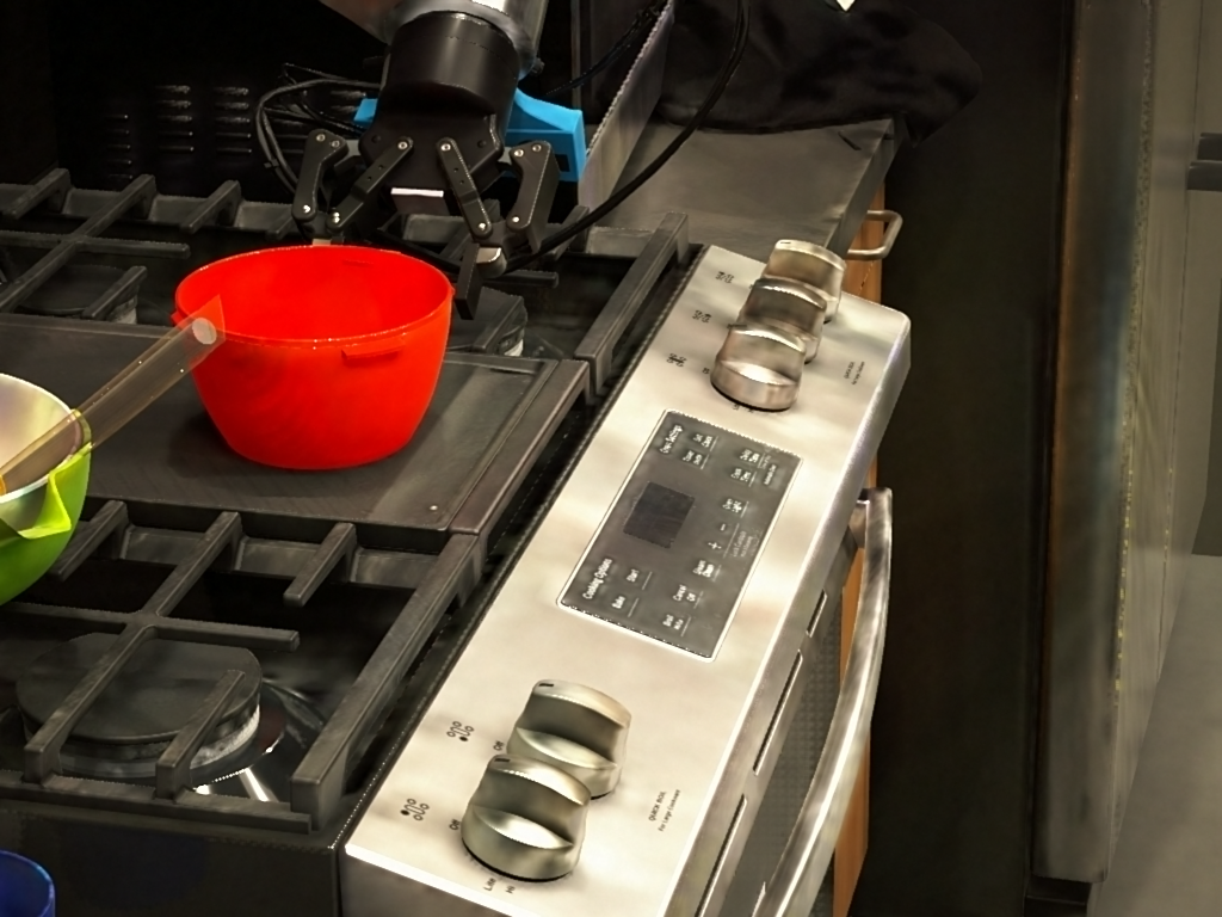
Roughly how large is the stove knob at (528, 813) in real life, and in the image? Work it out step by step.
Actual span ≈ 5.0 cm
Edges: (508, 877), (546, 761)
Apparent span = √((546 − 508)² + (877 − 761)²) = 122 px
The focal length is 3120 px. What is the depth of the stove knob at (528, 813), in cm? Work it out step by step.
Depth = focal length × actual span ÷ apparent span = 3120 × 5.0 ÷ 122 = 127.9 cm
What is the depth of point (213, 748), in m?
1.386
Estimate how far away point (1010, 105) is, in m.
2.608
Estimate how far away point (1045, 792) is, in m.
2.849
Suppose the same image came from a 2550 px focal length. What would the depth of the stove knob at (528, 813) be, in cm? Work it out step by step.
Depth = focal length × actual span ÷ apparent span = 2550 × 5.0 ÷ 122 = 104.5 cm
